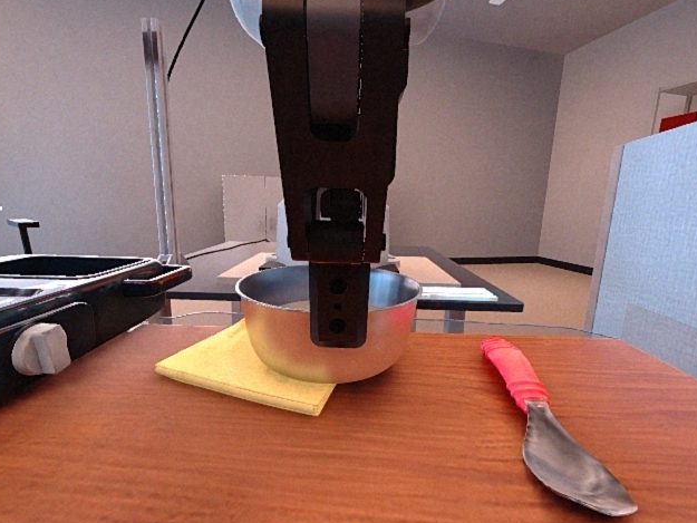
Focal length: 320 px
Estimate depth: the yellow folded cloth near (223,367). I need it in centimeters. It's roughly 18.6 cm from the lens.
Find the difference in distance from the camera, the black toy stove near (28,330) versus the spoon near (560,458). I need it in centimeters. 3.0 cm.
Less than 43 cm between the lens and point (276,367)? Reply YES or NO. YES
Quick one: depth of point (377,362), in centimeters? About 17.1 cm.
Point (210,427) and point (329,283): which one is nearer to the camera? Point (329,283) is nearer the lens.
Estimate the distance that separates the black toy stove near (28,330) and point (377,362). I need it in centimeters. Around 18.2 cm.
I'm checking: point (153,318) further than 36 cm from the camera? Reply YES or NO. YES
